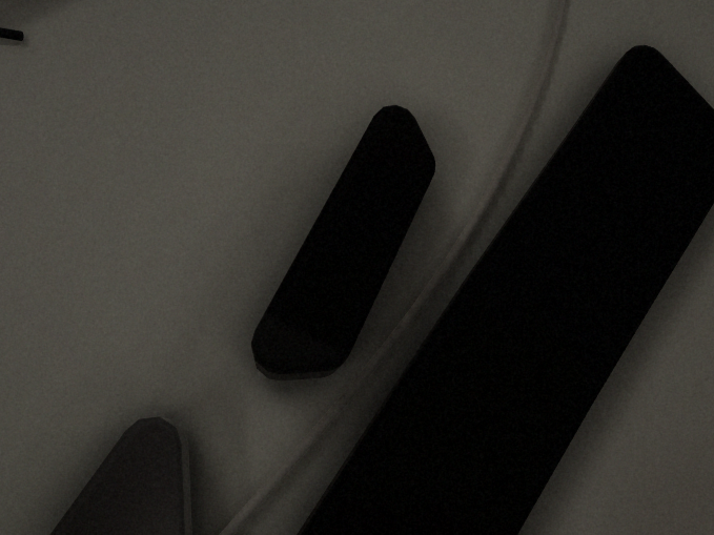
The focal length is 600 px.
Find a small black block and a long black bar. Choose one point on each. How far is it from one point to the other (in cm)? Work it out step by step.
Small black block: at (362, 241), depth: about 12.9 cm
Long black bar: at (484, 359), depth: about 13.2 cm
Difference in the image plane: about 3.8 cm
Depth difference = 13.2 - 12.9 = 0.3 cm
Straight-line distance = sqrt(difference in the image plane^2 + depth difference^2) = sqrt(3.8^2 + 0.3^2) = 3.8 cm
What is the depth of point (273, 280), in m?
0.146
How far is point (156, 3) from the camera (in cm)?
16.9
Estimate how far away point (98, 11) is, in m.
0.166
